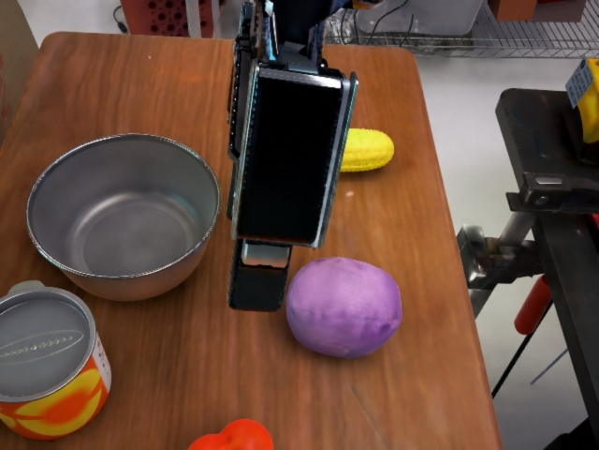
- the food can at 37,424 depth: 323 mm
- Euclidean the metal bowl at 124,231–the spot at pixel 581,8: 1686 mm
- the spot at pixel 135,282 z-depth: 364 mm
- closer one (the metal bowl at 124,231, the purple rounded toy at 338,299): the purple rounded toy
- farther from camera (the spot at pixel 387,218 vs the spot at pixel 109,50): the spot at pixel 109,50
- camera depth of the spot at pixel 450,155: 1599 mm
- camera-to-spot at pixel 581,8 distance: 1719 mm
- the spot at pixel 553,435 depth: 1156 mm
